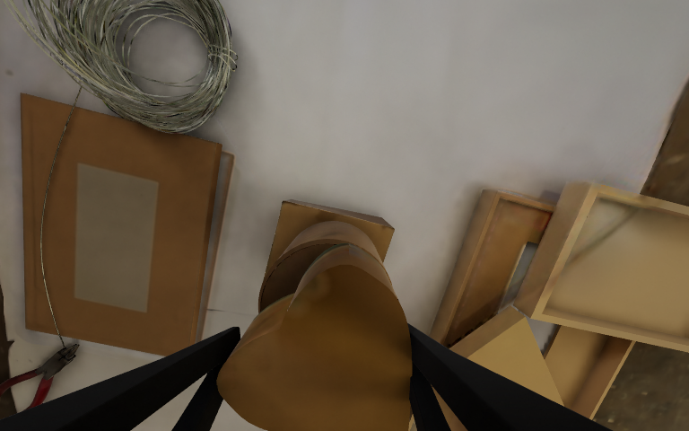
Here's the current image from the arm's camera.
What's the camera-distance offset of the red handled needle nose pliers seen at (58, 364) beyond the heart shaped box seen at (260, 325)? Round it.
14 cm
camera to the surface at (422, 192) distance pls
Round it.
21 cm
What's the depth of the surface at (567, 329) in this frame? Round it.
23 cm
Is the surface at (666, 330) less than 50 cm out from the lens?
yes
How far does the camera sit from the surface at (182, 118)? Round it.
18 cm
